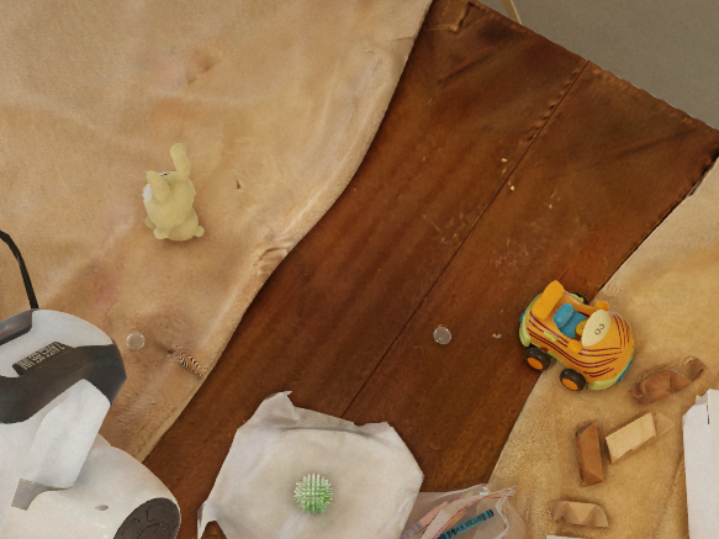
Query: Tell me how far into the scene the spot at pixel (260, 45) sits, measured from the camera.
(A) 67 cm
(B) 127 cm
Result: (B) 127 cm
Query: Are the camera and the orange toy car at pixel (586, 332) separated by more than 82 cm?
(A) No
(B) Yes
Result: (B) Yes
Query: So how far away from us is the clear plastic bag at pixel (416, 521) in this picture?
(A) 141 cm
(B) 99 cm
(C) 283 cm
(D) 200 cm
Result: (B) 99 cm
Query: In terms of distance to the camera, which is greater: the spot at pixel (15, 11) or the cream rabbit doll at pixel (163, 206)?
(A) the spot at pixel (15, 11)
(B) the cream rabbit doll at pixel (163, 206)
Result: (A) the spot at pixel (15, 11)
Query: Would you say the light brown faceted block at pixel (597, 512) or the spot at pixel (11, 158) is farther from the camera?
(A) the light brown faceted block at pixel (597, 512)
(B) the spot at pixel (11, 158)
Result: (B) the spot at pixel (11, 158)
